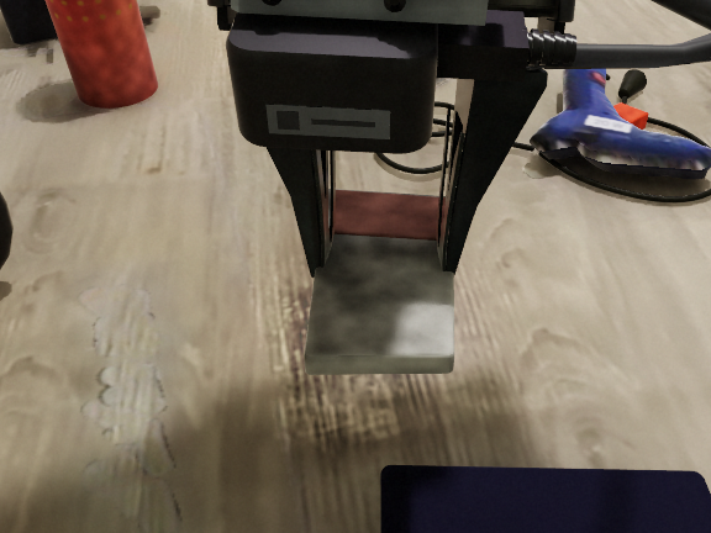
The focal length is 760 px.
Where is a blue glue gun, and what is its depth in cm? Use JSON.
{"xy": [622, 143], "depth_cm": 48.1}
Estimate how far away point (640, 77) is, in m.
0.573
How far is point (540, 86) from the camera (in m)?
0.213
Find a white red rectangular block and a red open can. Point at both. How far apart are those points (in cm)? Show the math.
White red rectangular block: pixel (377, 315), depth ≈ 23.8 cm
Red open can: pixel (93, 27), depth ≈ 51.6 cm
Offset across the image ≈ 27.3 cm
Depth offset = 51.6 − 23.8 = 27.8 cm
Straight-line distance = √(offset across the image² + depth offset²) = √(27.3² + 27.8²) = 39.0 cm
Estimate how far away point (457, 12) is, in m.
0.150
